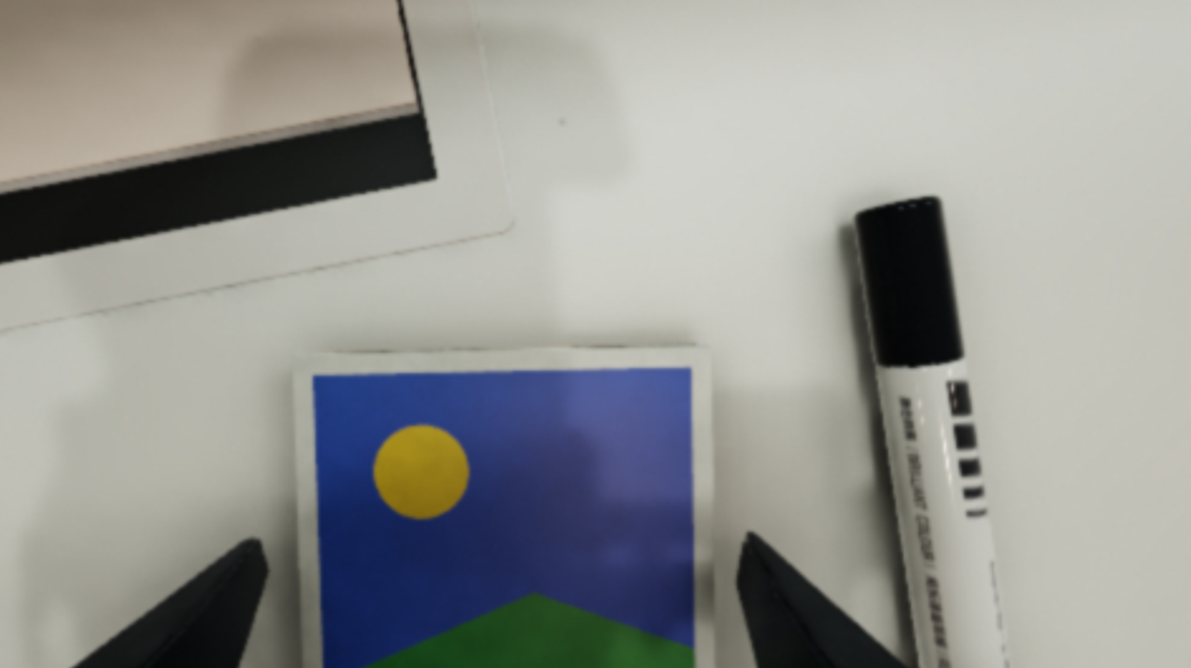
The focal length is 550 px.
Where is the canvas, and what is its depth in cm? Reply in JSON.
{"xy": [584, 586], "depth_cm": 10.7}
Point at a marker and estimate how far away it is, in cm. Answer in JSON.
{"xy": [914, 407], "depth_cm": 10.4}
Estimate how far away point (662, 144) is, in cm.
11.5
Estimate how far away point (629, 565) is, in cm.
10.7
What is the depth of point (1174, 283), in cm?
11.7
